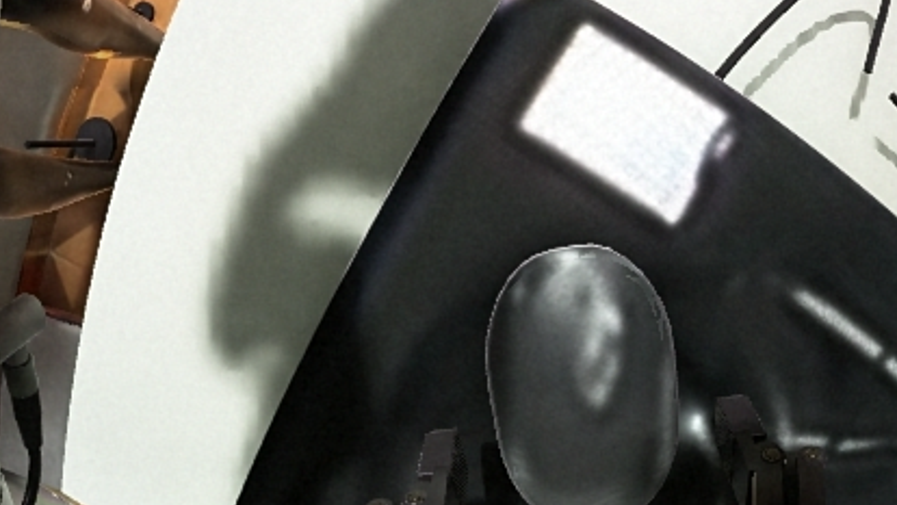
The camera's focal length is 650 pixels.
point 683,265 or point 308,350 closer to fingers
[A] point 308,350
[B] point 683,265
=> B
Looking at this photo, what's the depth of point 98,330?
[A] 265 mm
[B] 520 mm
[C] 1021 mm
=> A
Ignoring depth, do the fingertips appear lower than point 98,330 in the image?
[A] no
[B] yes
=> B
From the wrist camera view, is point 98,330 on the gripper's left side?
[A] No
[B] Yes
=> B
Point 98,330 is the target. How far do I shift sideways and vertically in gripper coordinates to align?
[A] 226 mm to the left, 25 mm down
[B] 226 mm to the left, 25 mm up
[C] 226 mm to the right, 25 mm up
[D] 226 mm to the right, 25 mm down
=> A
